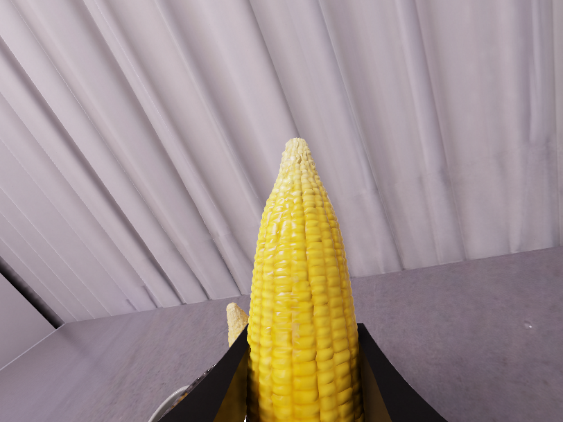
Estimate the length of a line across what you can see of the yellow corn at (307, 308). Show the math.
True size: about 5.0 cm
Endpoints: (249, 309), (354, 308)
Size in pixels = sqrt((354 - 249)^2 + (309 - 308)^2) = 105 px
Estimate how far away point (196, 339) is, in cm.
57.7
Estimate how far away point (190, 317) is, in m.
0.681
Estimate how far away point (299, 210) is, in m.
0.108
